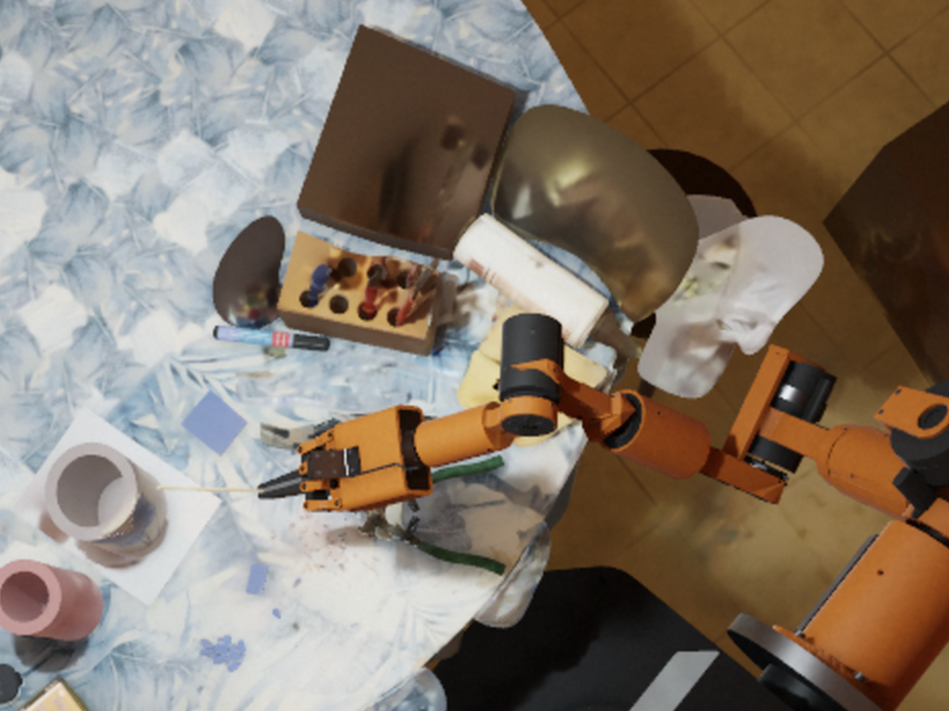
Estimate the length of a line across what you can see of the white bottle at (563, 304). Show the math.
Physical size ≈ 24.7 cm
Edge pixels: (465, 233), (638, 358)
Apparent size = √((638 - 465)² + (358 - 233)²) = 213 px
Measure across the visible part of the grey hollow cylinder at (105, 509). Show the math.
Physical size ≈ 9.7 cm
Edge pixels: (93, 542), (125, 457)
Apparent size = √((125 - 93)² + (542 - 457)²) = 91 px
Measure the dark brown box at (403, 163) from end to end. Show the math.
Physical size ≈ 23.4 cm
Edge pixels: (376, 243), (440, 59)
Apparent size = √((440 - 376)² + (243 - 59)²) = 195 px
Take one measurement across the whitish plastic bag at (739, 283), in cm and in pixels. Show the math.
Physical size ≈ 24.0 cm
Edge pixels: (708, 390), (759, 217)
Apparent size = √((759 - 708)² + (390 - 217)²) = 180 px
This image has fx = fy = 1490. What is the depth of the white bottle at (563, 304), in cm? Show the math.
Distance = focal length × physical size / apparent size = 1490 × 24.7 / 213 = 172.8 cm
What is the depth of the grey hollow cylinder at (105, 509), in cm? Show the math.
Distance = focal length × physical size / apparent size = 1490 × 9.7 / 91 = 158.8 cm
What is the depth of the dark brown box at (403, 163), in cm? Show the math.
Distance = focal length × physical size / apparent size = 1490 × 23.4 / 195 = 178.8 cm
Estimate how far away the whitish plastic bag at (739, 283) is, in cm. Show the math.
Distance = focal length × physical size / apparent size = 1490 × 24.0 / 180 = 198.7 cm
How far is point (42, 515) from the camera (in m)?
1.761
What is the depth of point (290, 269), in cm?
172.3
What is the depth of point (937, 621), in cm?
103.8
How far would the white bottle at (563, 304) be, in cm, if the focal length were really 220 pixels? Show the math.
Distance = focal length × physical size / apparent size = 220 × 24.7 / 213 = 25.5 cm
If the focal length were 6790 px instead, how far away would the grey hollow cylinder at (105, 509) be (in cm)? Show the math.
Distance = focal length × physical size / apparent size = 6790 × 9.7 / 91 = 723.8 cm
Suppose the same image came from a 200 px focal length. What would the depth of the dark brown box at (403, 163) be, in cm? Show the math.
Distance = focal length × physical size / apparent size = 200 × 23.4 / 195 = 24.0 cm
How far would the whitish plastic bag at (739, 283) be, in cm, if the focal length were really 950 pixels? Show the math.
Distance = focal length × physical size / apparent size = 950 × 24.0 / 180 = 126.7 cm
